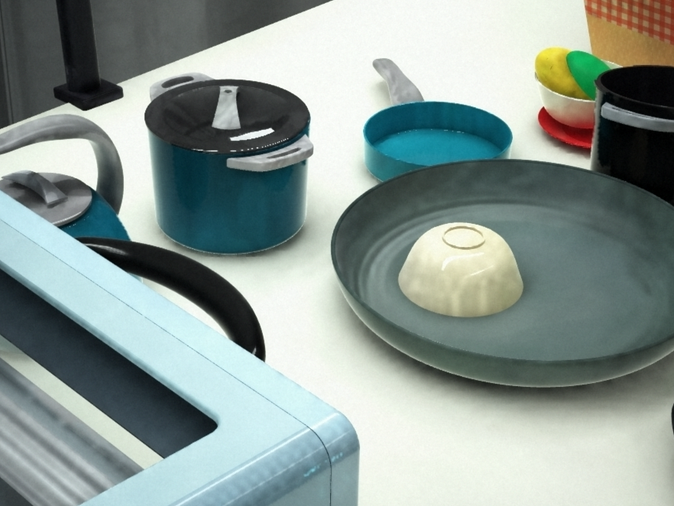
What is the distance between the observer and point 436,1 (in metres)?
1.421

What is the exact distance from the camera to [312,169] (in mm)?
1123

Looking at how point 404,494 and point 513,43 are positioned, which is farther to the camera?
point 513,43

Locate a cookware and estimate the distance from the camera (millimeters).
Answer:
[185, 124], 989 millimeters

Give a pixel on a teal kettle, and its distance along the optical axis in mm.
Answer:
[69, 126], 903 mm

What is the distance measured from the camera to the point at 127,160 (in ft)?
3.708

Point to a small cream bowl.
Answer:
[436, 282]

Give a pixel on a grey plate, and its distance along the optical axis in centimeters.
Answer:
[579,264], 99.8 centimeters

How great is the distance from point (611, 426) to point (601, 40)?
49.9 centimetres

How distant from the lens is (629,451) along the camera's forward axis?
2.756 ft

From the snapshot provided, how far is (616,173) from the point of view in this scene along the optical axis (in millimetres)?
1043

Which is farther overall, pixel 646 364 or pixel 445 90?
pixel 445 90

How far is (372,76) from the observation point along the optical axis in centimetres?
126.9

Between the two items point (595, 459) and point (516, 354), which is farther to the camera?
point (516, 354)

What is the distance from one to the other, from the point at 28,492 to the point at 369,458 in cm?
33.6

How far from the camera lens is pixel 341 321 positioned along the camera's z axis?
94.7 cm

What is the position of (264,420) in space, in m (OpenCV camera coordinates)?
(-0.026, 0.060, 0.534)

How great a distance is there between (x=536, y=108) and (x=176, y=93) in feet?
1.092

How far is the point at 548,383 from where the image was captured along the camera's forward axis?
864 millimetres

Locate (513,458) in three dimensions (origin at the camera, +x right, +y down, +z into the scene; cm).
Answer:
(9.9, 11.5, 83.3)

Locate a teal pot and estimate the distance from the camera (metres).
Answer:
(183, 184), 0.987 metres

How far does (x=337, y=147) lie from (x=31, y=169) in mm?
234
